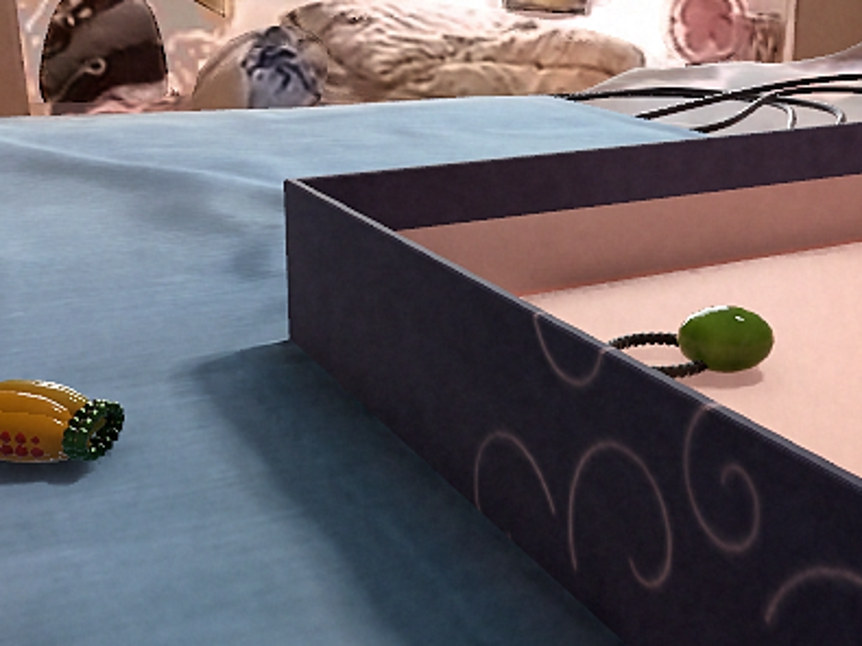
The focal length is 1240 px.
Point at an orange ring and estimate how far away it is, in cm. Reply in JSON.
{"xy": [12, 420], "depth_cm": 16.9}
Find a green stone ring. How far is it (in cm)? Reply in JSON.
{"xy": [732, 352], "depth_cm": 19.7}
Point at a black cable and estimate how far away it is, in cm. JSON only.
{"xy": [775, 97], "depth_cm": 88.2}
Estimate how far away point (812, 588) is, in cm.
10.2
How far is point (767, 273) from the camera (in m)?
0.262
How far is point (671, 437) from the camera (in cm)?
11.8
